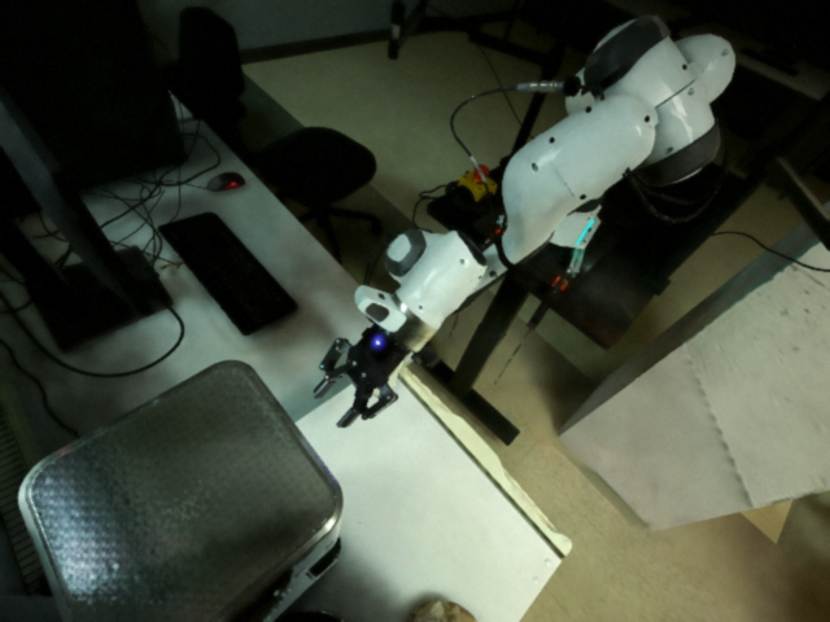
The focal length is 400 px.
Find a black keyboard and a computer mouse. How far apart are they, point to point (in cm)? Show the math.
Black keyboard: at (254, 303), depth ~ 100.8 cm
Computer mouse: at (228, 178), depth ~ 125.2 cm
Difference in the image plane ~ 44.1 cm
Depth difference = 125.2 - 100.8 = 24.4 cm
Distance = sqrt(difference in the image plane**2 + depth difference**2) = sqrt(44.1**2 + 24.4**2) = 50.4 cm
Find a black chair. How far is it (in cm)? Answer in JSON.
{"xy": [322, 182], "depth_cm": 173.2}
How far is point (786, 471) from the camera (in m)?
1.044
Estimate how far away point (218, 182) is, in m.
1.243
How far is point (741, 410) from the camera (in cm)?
105.8
